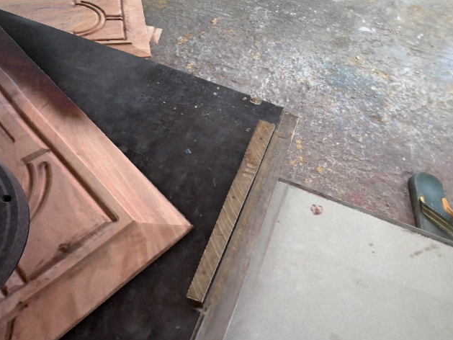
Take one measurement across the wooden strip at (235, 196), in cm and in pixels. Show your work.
Physical size: about 24.1 cm
Endpoints: (193, 299), (267, 121)
Size in pixels = sqrt((267 - 193)^2 + (299 - 121)^2) = 193 px
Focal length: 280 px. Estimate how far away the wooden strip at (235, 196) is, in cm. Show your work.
Distance = focal length * physical size / size in pixels = 280 * 24.1 / 193 = 35.0 cm
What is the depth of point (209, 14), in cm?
92.4
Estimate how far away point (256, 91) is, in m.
0.777
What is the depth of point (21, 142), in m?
0.319
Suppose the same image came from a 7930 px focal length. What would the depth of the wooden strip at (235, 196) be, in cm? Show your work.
Distance = focal length * physical size / size in pixels = 7930 * 24.1 / 193 = 990.2 cm
